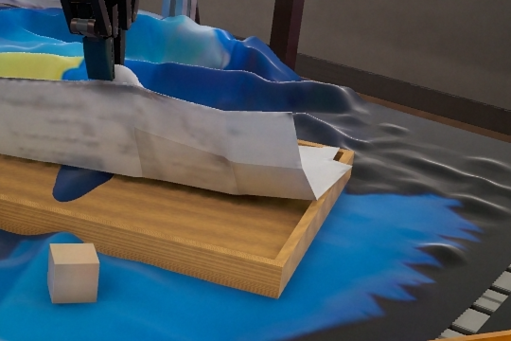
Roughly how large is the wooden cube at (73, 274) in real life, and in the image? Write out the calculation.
Real size ≈ 4.1 cm
Opposite edges: (73, 243), (73, 302)
Size in the image = 302 − 243 = 59 px
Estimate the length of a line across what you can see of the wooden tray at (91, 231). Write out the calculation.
Real size ≈ 1.9 cm
Opposite edges: (89, 241), (95, 216)
Size in the image = √((95 − 89)² + (241 − 216)²) = 26 px
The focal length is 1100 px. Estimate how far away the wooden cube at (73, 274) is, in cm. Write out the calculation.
Depth = focal length × real size ÷ size in the image = 1100 × 4.1 ÷ 59 = 76.4 cm
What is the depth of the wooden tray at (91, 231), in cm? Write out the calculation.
Depth = focal length × real size ÷ size in the image = 1100 × 1.9 ÷ 26 = 80.4 cm
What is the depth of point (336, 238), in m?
0.876
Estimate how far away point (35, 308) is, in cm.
71.9
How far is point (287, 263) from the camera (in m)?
0.775
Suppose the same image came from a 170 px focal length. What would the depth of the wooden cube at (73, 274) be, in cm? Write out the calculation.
Depth = focal length × real size ÷ size in the image = 170 × 4.1 ÷ 59 = 11.8 cm
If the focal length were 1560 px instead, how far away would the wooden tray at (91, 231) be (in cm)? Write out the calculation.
Depth = focal length × real size ÷ size in the image = 1560 × 1.9 ÷ 26 = 114.0 cm
